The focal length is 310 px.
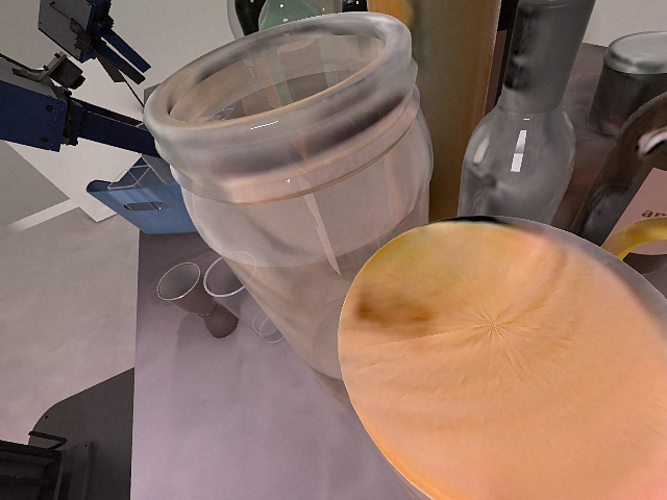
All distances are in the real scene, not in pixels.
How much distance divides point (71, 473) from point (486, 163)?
1.148 m

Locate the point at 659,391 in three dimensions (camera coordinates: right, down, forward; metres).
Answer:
(0.071, 0.031, 0.067)

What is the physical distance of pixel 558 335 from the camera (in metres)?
0.078

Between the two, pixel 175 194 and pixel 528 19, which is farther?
pixel 175 194

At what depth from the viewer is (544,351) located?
0.252 ft

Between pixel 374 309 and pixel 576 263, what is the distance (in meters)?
0.060

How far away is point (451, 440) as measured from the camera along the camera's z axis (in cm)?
6.9

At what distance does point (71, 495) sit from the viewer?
2.467 feet

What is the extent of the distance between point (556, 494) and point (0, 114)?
1.251 feet

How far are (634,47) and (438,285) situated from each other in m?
0.482

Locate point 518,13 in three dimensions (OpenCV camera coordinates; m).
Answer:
(0.087, -0.112, 0.146)

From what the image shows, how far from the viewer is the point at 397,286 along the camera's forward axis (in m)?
0.098

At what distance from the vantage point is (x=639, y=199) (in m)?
0.234

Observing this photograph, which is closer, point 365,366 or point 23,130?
point 365,366

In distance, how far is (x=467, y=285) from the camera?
0.093 meters

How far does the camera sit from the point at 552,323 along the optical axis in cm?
8.1

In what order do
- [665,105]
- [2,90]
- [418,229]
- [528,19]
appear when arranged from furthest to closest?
[2,90], [665,105], [528,19], [418,229]
